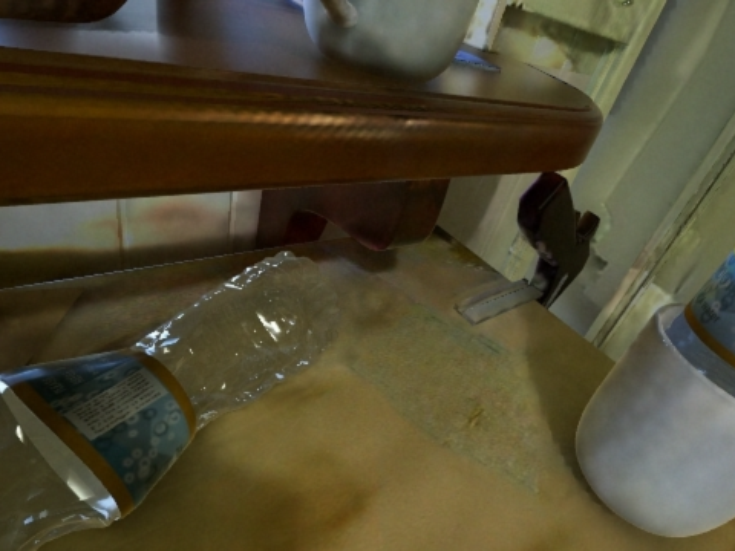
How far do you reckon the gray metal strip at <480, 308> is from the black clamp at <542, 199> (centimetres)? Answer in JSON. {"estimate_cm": 9.7}
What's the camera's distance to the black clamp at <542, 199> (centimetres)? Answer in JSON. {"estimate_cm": 29.7}
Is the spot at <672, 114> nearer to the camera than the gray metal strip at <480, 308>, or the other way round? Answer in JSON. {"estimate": "gray metal strip at <480, 308>"}
